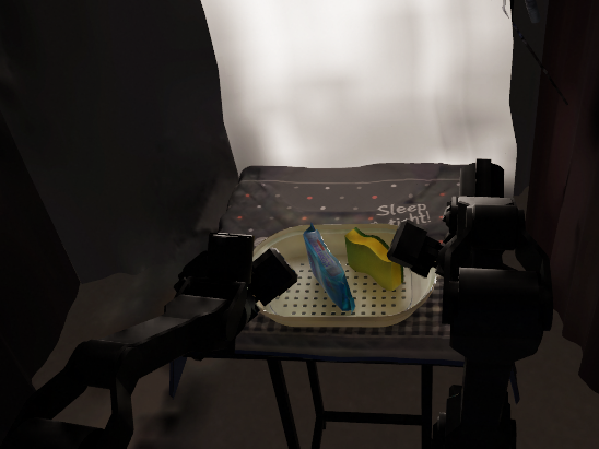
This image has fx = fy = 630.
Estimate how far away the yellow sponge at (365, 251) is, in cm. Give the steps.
Actual size ≈ 12.0 cm
Opposite edges: (347, 233), (398, 285)
Size in the image = √((398 − 347)² + (285 − 233)²) = 73 px
Distance from the camera = focal length × actual size / size in the image = 630 × 12.0 / 73 = 103.6 cm
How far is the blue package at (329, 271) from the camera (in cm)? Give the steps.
Actual size ≈ 15.1 cm
Opposite edges: (302, 233), (354, 308)
Size in the image = √((354 − 302)² + (308 − 233)²) = 91 px
Distance from the camera = focal length × actual size / size in the image = 630 × 15.1 / 91 = 104.5 cm
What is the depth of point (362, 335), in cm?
96.5
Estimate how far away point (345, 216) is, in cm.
119.7
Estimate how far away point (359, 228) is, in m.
1.09
